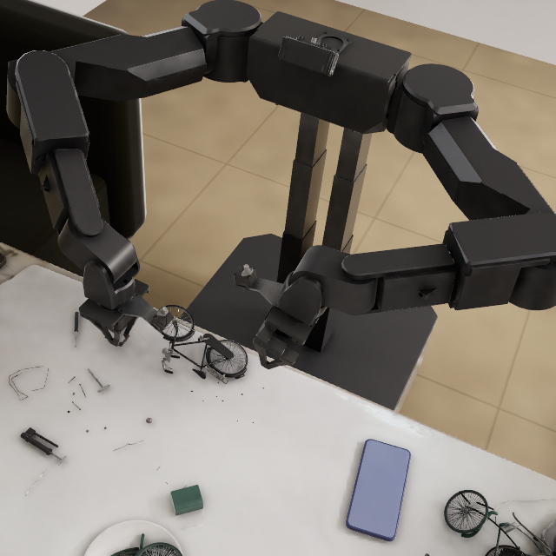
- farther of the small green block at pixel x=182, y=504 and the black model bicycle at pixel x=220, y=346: black model bicycle
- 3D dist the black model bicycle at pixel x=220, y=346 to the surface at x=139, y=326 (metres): 0.16
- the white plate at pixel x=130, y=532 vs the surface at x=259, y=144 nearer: white plate at pixel x=130, y=532
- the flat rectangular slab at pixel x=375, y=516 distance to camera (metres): 1.10
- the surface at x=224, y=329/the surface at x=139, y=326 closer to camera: surface at x=139, y=326
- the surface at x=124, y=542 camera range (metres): 1.05
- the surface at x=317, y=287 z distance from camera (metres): 1.02
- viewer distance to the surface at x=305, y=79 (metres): 1.31
